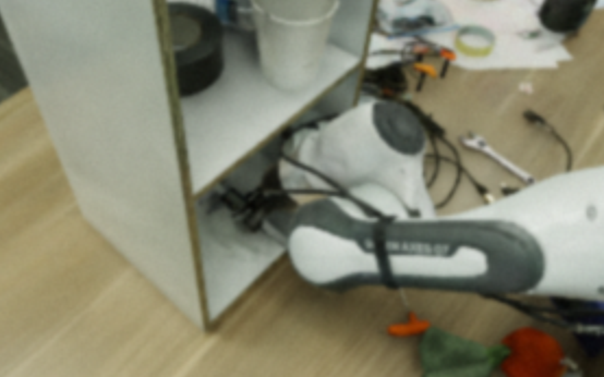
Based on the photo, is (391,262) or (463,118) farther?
(463,118)

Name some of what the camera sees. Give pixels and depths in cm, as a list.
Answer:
- toy [461,360]: 74.0 cm
- white cup [286,51]: 58.0 cm
- white papers [511,16]: 130.8 cm

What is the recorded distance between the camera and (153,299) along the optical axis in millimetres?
801

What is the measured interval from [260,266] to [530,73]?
737 mm

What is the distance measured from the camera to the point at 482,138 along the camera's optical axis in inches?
41.05

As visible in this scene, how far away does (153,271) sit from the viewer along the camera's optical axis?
76.7 centimetres

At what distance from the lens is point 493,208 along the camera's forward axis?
1.540 ft

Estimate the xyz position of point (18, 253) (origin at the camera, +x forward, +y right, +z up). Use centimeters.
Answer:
(82.6, -45.5, -10.5)

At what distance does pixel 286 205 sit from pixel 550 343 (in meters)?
0.375

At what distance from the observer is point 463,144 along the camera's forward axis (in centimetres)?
103.5

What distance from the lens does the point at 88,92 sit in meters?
0.528

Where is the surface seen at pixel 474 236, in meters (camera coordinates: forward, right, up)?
(0.455, 0.134, -0.037)

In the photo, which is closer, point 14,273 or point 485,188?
point 14,273

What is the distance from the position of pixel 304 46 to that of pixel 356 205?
0.579 ft

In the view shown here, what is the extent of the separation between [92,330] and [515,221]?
592mm

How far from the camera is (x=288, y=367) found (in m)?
0.759

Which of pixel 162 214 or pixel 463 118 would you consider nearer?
pixel 162 214

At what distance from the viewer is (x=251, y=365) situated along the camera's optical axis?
756mm
